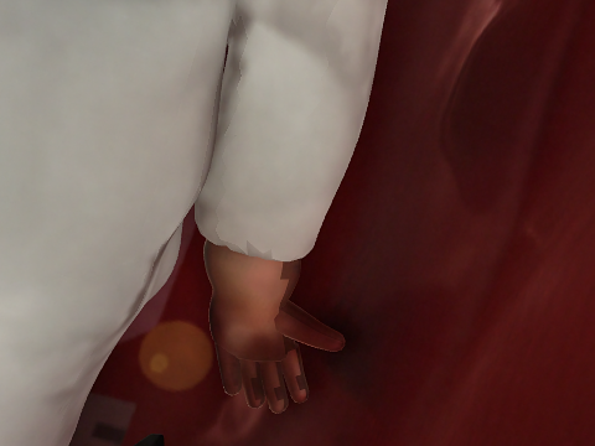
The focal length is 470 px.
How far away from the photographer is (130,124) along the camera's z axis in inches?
4.36

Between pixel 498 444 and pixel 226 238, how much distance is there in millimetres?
97

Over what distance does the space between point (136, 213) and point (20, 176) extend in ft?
0.088

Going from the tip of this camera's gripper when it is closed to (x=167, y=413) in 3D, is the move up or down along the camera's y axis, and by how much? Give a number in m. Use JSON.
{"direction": "down", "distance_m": 0.022}

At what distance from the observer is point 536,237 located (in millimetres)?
142

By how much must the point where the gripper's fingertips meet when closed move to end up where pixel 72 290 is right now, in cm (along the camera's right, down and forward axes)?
(-5.0, -3.7, 0.7)

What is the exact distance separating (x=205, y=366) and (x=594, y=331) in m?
0.133

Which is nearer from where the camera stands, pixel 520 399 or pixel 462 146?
pixel 520 399

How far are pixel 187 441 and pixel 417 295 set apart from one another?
0.352ft

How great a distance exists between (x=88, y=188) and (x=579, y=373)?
5.02 inches

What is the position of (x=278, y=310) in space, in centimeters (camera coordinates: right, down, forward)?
(-0.7, 3.1, 16.6)

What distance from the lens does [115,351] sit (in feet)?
0.599

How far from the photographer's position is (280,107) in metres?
0.133

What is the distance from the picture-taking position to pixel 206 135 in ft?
0.429

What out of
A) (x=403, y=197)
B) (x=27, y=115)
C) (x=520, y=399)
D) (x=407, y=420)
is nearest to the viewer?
(x=27, y=115)

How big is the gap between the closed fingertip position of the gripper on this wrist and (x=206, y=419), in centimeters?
9.3

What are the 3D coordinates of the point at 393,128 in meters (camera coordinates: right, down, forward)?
(0.037, -0.036, 0.182)

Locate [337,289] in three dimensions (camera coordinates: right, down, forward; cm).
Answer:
(1.6, 2.6, 18.3)

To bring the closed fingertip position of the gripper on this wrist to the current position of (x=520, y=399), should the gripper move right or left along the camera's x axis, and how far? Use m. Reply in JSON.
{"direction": "right", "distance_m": 0.064}

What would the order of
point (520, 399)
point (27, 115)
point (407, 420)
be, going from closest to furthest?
point (27, 115) → point (520, 399) → point (407, 420)

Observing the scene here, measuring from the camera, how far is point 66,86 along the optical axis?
0.102m

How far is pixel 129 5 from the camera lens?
0.106 m

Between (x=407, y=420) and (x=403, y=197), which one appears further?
(x=403, y=197)

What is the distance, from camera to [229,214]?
5.73 inches

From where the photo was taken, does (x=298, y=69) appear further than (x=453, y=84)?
No

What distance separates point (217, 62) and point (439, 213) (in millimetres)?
92

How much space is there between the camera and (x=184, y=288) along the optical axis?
0.183 m
